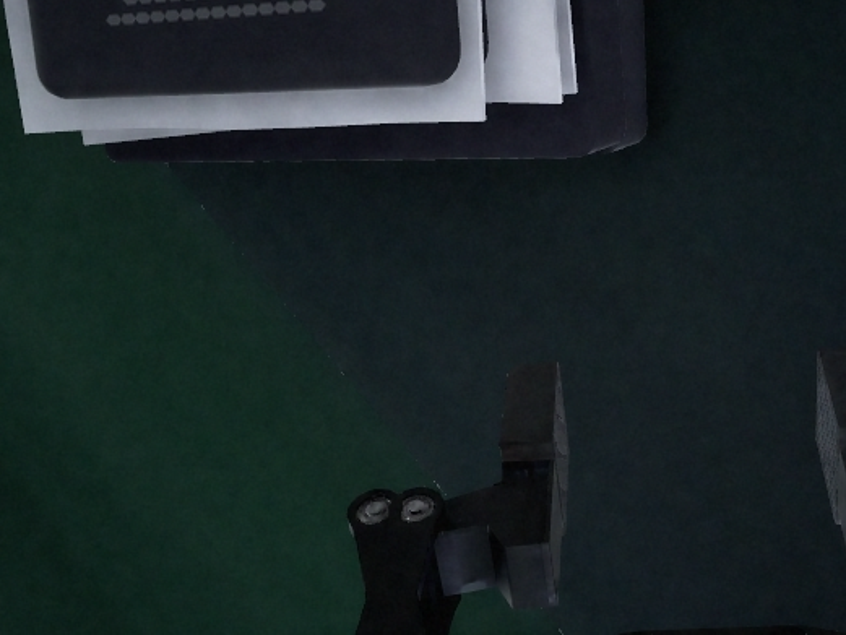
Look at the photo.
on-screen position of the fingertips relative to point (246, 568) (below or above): Above.
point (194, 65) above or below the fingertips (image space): Above.
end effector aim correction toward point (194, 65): Left 0.108 meters, up 0.010 meters.
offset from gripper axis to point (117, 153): Left 0.156 meters, down 0.043 meters.
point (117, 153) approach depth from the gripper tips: 0.163 meters.
